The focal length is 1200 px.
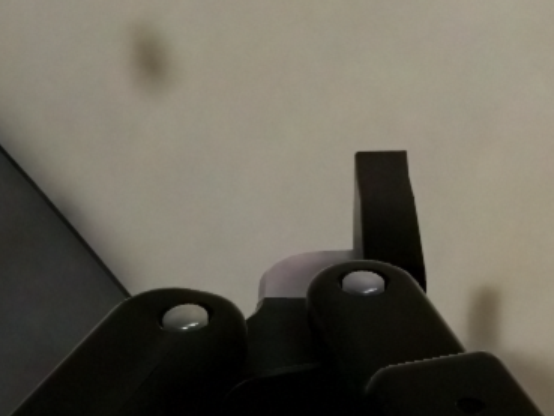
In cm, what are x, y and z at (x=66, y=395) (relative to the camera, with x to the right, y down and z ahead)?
(-1.9, 1.7, 10.9)

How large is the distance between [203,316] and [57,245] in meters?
0.229

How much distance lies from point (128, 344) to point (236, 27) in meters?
0.228

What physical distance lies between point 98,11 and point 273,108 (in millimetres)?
56

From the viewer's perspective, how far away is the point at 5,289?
30.3 centimetres

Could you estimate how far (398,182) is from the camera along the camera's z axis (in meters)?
0.156

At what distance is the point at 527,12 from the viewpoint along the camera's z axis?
331 mm

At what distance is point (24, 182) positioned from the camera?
349 mm

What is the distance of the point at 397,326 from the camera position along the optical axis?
0.384ft

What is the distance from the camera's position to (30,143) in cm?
35.1

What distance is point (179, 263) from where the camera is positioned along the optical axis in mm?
366

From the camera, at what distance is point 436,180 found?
13.88 inches

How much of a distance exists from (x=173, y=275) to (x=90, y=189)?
36mm

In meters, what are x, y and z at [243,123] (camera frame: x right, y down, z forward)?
(-0.010, -0.024, 0.347)

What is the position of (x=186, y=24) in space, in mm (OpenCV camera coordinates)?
(-25, -51, 336)

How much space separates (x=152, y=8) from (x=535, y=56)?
10.9 cm

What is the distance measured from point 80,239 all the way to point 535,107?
0.139 meters

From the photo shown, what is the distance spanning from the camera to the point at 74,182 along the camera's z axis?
1.168ft
